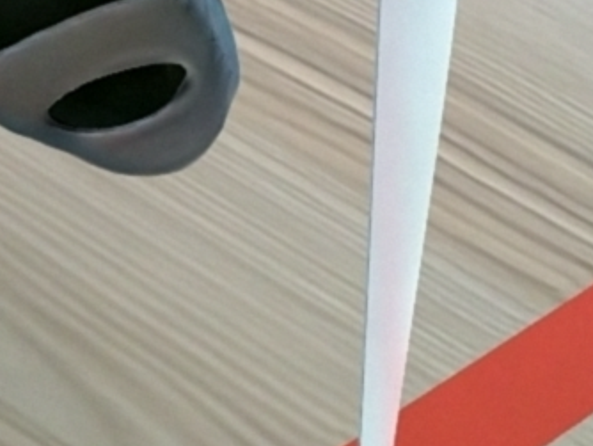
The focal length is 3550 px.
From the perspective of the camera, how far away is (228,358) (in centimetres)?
54.2

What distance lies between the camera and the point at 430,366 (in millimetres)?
546

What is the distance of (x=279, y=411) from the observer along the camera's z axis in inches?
20.97

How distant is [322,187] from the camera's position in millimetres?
582

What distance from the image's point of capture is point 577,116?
1.998ft

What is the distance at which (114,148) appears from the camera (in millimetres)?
366

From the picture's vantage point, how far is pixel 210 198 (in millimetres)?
575

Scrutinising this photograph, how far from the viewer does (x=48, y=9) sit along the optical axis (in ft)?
1.165

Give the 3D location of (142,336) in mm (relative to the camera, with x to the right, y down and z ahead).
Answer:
(-23, 17, 543)

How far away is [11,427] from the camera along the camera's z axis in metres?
0.522
